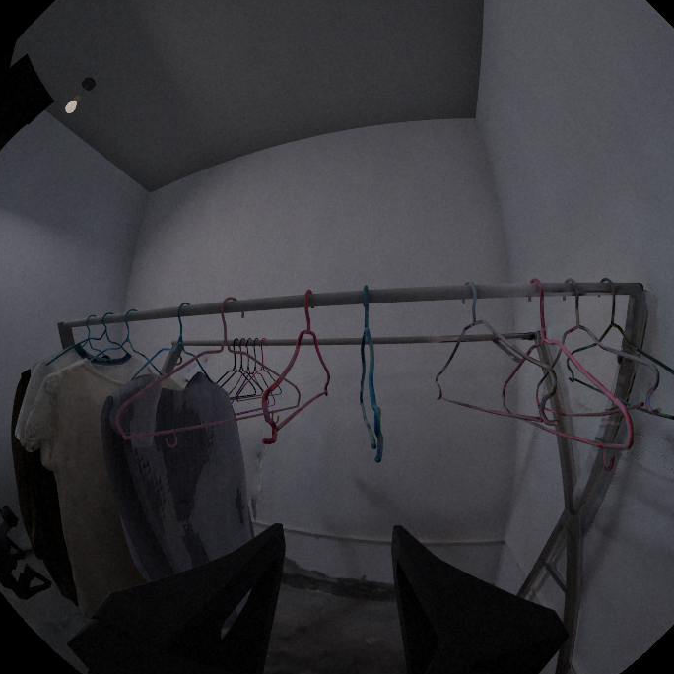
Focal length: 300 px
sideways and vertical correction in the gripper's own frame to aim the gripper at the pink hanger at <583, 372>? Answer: Aligning the claw with the pink hanger at <583, 372> in gripper coordinates takes 10.4in right and 0.8in up.
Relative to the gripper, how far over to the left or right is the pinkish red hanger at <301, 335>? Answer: Probably 2.5in left.
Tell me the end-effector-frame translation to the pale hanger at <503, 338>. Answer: Move the gripper 7.0in right, 2.2in up and 8.8in forward.
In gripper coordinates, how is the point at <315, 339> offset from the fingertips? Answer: The fingertips will meet the point at <315, 339> after a gripper-frame move of 2.1in left, 1.4in up and 16.1in forward.
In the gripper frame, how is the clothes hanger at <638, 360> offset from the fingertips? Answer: Go 12.6in right, 1.5in up and 5.1in forward.
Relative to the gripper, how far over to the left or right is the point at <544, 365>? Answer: Probably 7.1in right.
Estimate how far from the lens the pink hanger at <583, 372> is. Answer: It's roughly 10.5in from the lens.
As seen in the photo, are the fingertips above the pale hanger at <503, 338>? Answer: No.
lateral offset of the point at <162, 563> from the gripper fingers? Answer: Something like 10.7in left.
